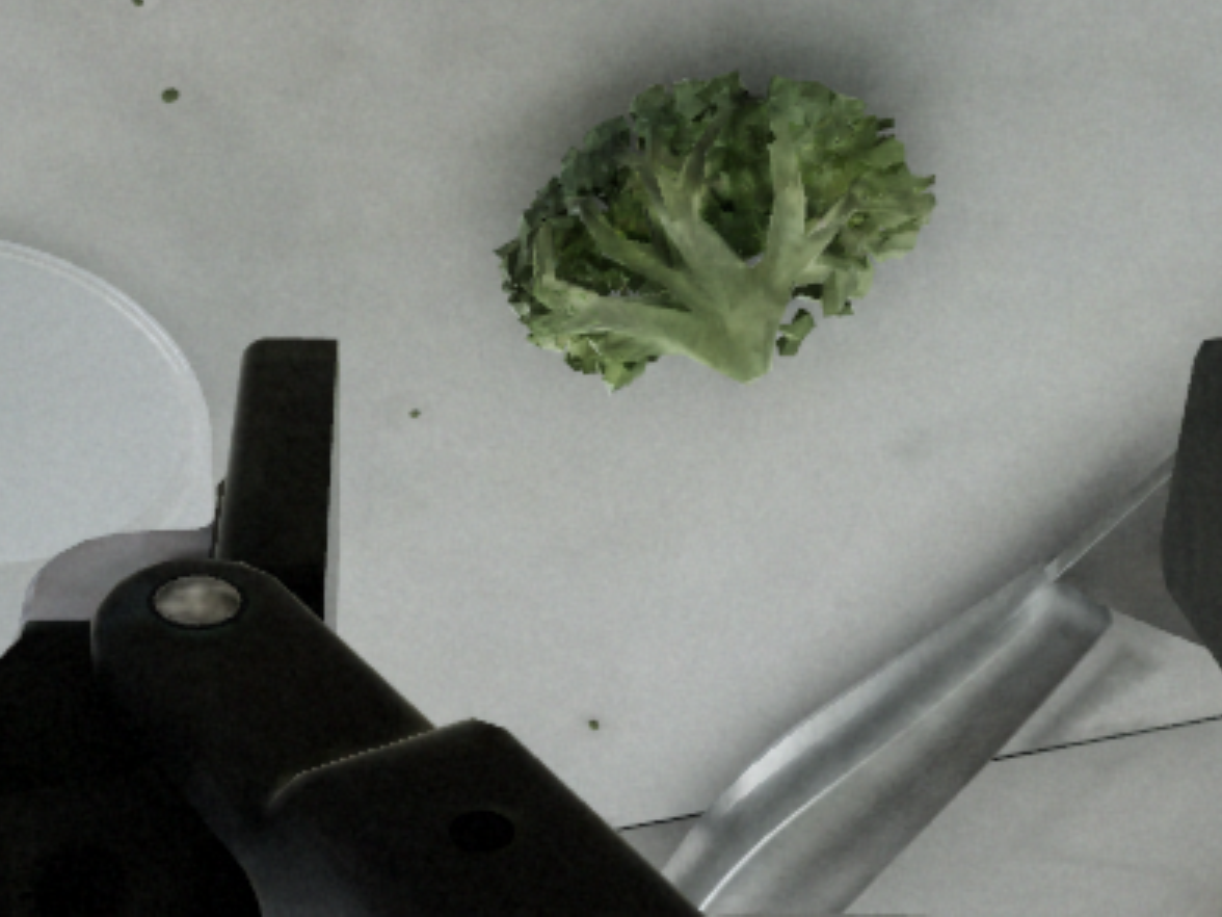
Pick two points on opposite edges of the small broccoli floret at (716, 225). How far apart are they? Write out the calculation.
Actual span ~ 3.8 cm
Opposite edges: (544, 349), (871, 115)
Apparent span = sqrt((871 - 544)**2 + (349 - 115)**2) = 402 px
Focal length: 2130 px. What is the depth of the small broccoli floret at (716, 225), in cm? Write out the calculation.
Distance from the camera = focal length * actual span / apparent span = 2130 * 3.8 / 402 = 20.1 cm
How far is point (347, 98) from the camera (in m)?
0.22
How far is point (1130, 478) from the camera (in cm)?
25.5
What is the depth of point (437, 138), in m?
0.22
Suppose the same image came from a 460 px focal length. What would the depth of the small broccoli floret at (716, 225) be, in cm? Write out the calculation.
Distance from the camera = focal length * actual span / apparent span = 460 * 3.8 / 402 = 4.3 cm
